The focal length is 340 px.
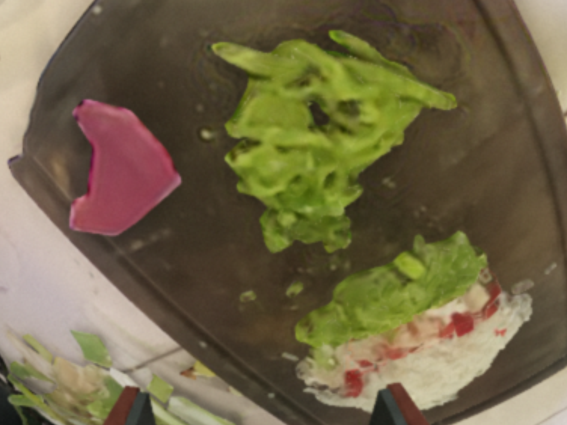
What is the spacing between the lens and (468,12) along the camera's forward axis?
0.087 meters

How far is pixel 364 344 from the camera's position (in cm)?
14.8

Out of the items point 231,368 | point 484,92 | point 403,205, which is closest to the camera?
point 484,92

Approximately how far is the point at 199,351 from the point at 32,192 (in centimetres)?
11.8

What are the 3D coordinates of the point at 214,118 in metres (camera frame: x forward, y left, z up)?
(0.109, 0.023, 0.032)

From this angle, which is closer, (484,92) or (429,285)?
(484,92)

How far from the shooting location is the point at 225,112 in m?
0.108

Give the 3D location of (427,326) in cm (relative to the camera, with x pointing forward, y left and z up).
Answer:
(13.7, -6.5, -5.0)

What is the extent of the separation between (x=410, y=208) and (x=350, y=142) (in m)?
0.039

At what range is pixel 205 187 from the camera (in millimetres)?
121

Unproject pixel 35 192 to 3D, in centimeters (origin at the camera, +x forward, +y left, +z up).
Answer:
(12.6, 11.3, 1.0)

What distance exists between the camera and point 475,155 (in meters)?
0.110

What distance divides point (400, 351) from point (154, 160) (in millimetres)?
132

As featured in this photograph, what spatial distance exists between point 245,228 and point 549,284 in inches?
6.11

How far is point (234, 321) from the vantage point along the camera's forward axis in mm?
152

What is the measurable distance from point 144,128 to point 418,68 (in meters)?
0.094

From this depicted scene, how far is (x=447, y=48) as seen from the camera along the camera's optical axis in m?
0.094

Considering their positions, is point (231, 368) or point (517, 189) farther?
point (231, 368)

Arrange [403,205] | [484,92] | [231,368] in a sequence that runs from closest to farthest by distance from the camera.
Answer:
1. [484,92]
2. [403,205]
3. [231,368]

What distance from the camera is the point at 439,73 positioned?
0.321 feet

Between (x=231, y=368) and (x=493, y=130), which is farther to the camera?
(x=231, y=368)

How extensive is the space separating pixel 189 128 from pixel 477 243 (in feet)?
0.400

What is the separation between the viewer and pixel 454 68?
0.096m
